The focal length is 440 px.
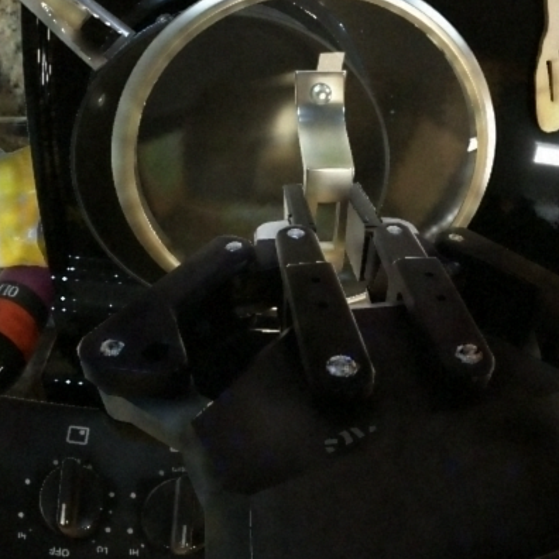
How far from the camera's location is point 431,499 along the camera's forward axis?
1.59 inches

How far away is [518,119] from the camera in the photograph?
0.353 metres

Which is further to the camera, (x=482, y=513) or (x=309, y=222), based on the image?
(x=309, y=222)

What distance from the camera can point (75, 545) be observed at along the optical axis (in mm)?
225

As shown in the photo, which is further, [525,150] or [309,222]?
[525,150]

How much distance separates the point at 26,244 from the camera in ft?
1.215

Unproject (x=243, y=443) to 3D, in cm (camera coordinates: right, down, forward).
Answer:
(-0.6, 2.8, 7.2)

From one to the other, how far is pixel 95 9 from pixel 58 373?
1.024 ft

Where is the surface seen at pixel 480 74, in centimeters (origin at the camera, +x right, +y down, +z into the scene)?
(8.8, -8.4, 16.0)

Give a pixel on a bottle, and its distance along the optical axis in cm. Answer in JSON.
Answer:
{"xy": [10, 332], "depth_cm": 34.4}

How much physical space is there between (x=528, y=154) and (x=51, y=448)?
1.575ft

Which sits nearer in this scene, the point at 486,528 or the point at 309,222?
the point at 486,528

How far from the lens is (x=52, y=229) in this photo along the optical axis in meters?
0.363

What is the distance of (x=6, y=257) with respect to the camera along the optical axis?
371mm

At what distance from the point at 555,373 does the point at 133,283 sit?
1.226 ft

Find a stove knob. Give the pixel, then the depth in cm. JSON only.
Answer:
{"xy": [67, 489], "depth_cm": 22.2}

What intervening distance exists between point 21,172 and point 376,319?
15.42 inches

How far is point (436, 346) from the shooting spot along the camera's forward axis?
83 mm

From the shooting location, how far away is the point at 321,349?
83mm
